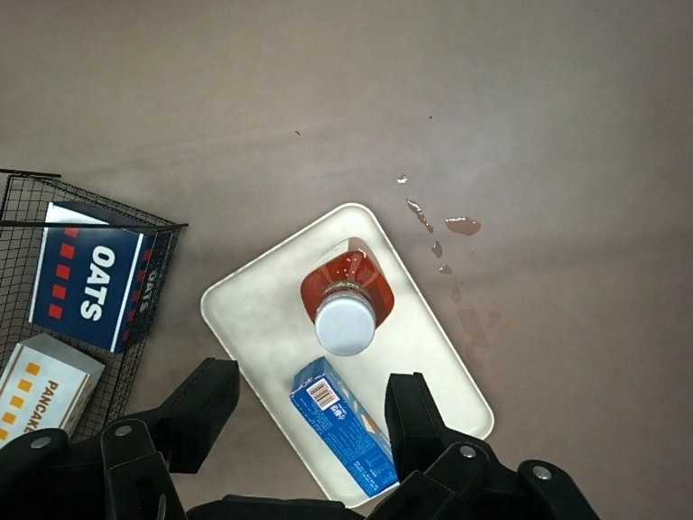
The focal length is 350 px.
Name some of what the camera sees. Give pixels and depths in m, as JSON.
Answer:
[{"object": "black wire shelf", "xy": [168, 227], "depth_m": 0.410}]

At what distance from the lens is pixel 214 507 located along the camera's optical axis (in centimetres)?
8.0

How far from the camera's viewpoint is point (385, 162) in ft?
1.459

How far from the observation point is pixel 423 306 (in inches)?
18.14

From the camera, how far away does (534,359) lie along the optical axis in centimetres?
47.7

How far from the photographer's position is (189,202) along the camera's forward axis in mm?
457

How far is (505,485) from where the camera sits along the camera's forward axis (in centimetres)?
9.3

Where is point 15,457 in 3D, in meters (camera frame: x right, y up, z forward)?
(-0.084, -0.050, 0.088)

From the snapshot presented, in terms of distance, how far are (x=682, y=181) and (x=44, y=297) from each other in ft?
2.636

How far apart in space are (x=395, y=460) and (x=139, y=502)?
0.076 m

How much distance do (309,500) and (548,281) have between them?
0.469m

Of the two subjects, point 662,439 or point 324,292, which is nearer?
point 324,292

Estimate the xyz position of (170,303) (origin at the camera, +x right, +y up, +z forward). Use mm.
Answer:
(-243, -60, 476)

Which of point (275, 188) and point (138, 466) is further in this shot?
point (275, 188)

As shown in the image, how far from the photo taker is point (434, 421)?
12.1 cm

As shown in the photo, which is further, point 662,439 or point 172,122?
point 662,439

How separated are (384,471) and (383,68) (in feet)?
1.660

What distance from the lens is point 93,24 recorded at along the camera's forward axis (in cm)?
42.8
